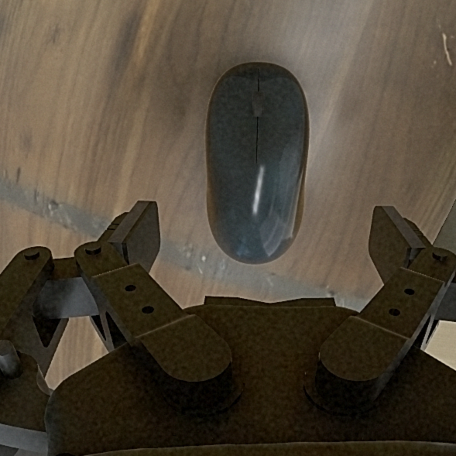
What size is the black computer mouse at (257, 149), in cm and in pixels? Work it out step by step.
Real size ≈ 11.4 cm
Edge pixels: (257, 61), (257, 264)
Size in the image = 264 - 61 = 203 px
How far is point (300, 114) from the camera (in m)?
0.20
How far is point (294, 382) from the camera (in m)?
0.06
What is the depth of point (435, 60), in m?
0.21
